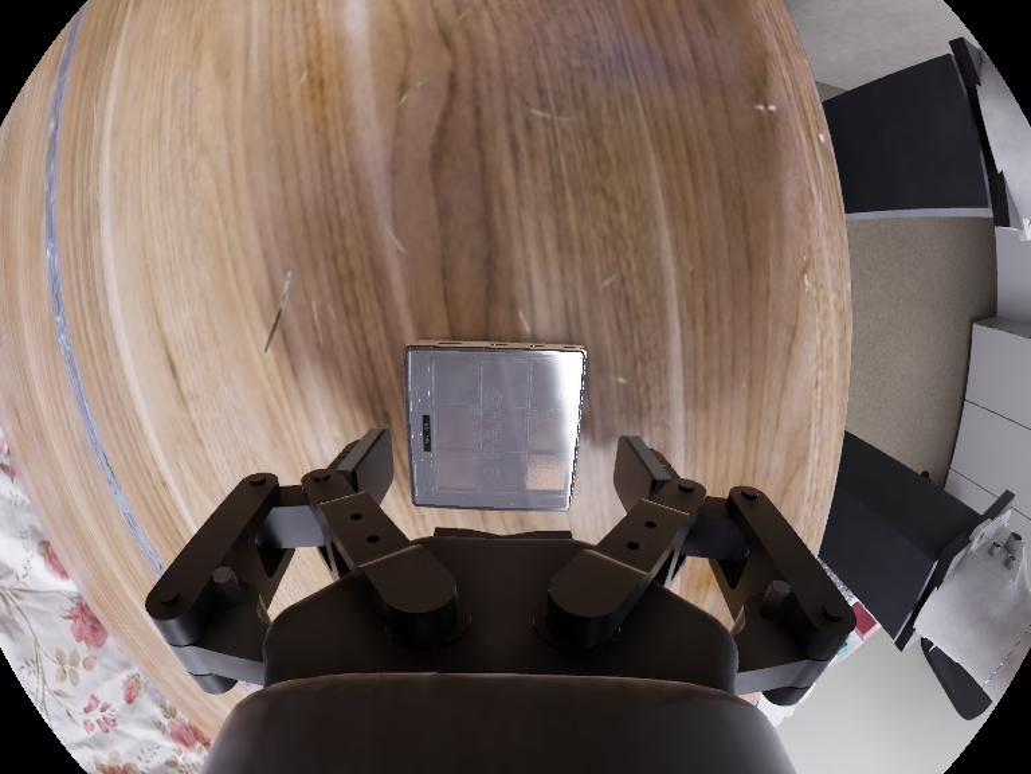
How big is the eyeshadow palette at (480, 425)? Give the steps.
True span ≈ 6.7 cm
Edge pixels: (405, 423), (579, 428)
Apparent span = √((579 − 405)² + (428 − 423)²) = 174 px
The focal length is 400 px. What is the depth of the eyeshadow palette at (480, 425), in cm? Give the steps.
Depth = focal length × true span ÷ apparent span = 400 × 6.7 ÷ 174 = 15.4 cm
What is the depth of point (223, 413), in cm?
15.9
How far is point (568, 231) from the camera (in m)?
0.143
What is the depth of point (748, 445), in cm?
17.0
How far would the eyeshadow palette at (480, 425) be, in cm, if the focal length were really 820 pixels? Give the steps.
Depth = focal length × true span ÷ apparent span = 820 × 6.7 ÷ 174 = 31.6 cm
